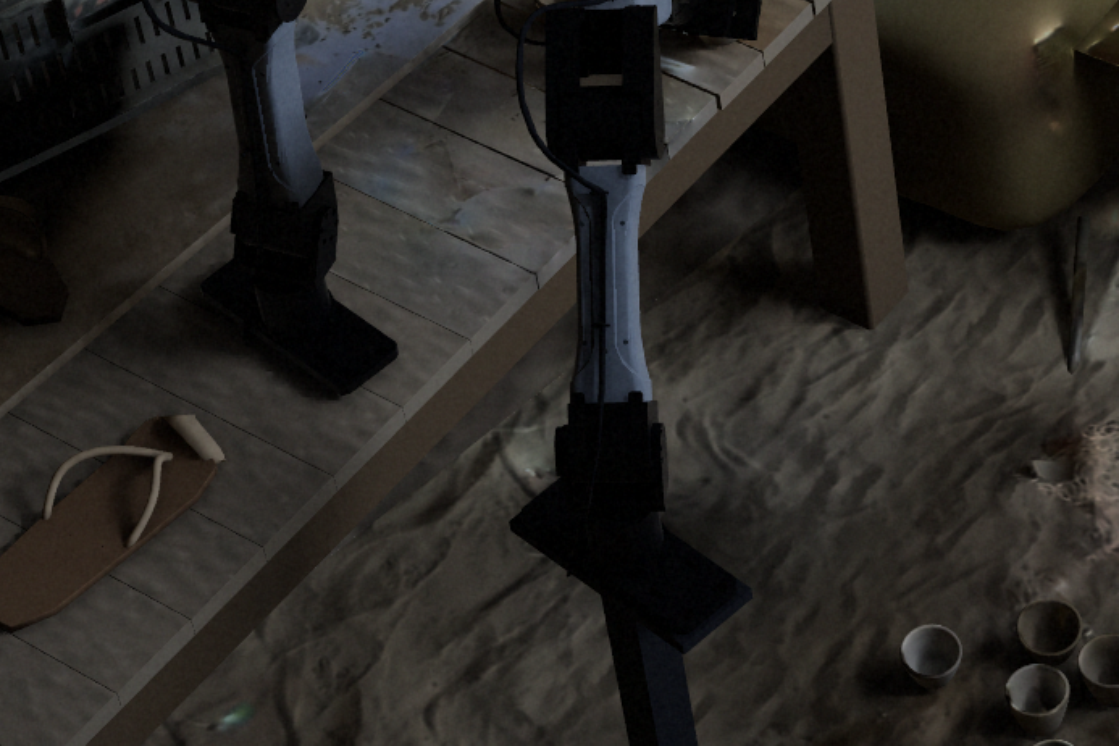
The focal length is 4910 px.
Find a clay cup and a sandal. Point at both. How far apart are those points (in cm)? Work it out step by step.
Clay cup: pixel (1048, 627), depth ≈ 458.2 cm
Sandal: pixel (110, 496), depth ≈ 421.5 cm
Gap across the image ≈ 86.0 cm
Depth gap = 458.2 − 421.5 = 36.7 cm
Straight-line distance = √(gap across the image² + depth gap²) = √(86.0² + 36.7²) = 93.5 cm
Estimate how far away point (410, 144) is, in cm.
449.3
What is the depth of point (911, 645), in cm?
456.7
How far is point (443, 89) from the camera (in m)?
4.540
